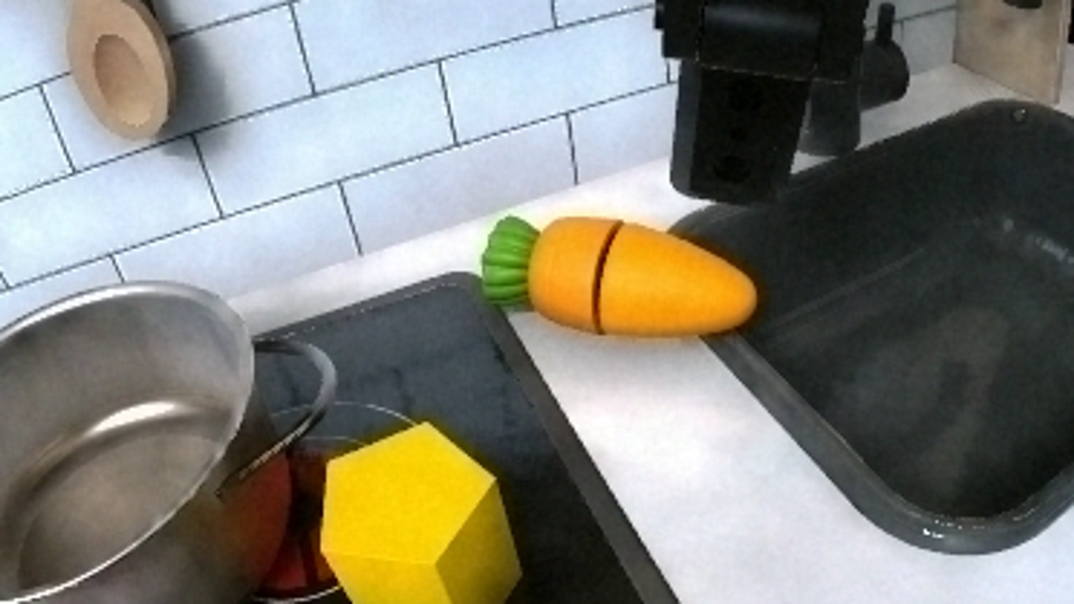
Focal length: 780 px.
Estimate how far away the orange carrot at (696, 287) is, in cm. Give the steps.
Real size ≈ 4.7 cm
Edges: (601, 276), (755, 295)
Size in the image = √((755 - 601)² + (295 - 276)²) = 155 px
Depth = focal length · real size / size in the image = 780 · 4.7 / 155 = 23.7 cm
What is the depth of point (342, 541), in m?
0.148
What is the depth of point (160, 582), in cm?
14.9
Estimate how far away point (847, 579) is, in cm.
16.0
